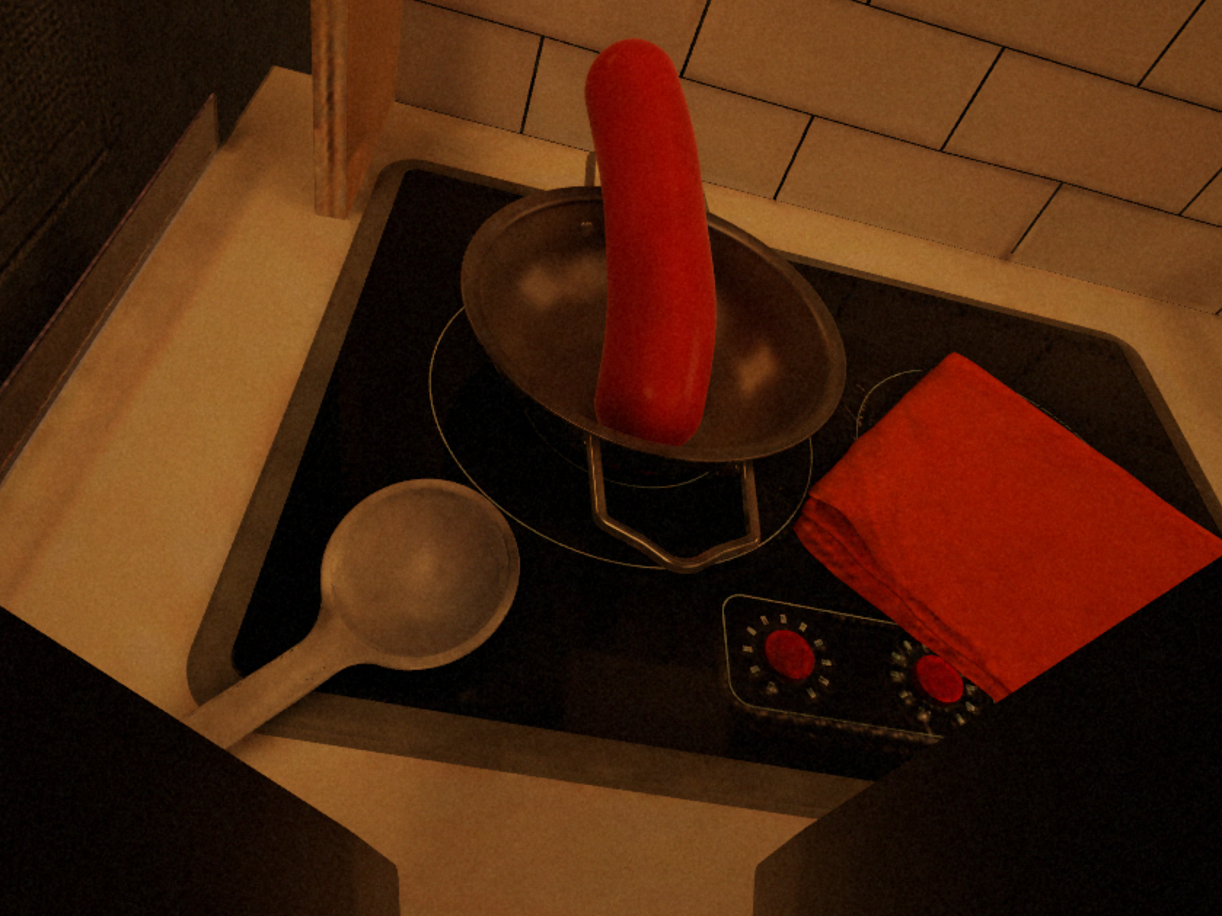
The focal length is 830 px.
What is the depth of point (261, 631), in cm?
16.2
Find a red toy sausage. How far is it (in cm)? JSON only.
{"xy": [672, 283], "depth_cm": 19.6}
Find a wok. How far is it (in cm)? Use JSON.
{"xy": [525, 297], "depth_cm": 22.6}
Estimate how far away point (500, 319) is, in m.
0.215
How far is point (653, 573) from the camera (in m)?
0.193
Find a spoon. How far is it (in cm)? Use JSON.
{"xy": [398, 597], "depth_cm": 17.0}
